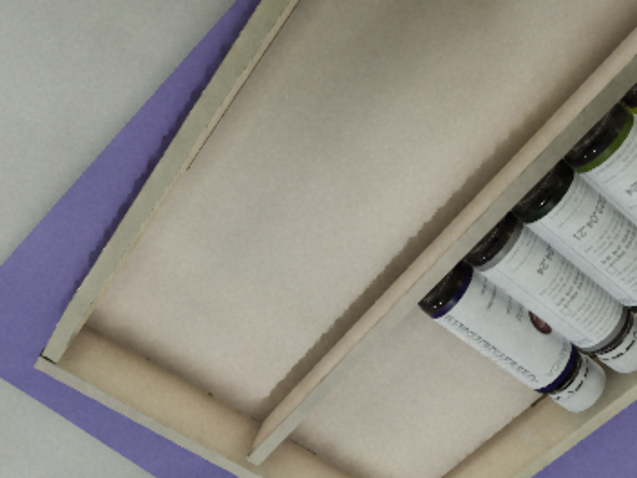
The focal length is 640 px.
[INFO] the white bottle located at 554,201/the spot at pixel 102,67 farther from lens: The spot at pixel 102,67
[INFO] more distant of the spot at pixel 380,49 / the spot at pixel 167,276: The spot at pixel 167,276
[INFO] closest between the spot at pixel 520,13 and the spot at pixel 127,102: The spot at pixel 520,13
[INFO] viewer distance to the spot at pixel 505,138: 0.212 m
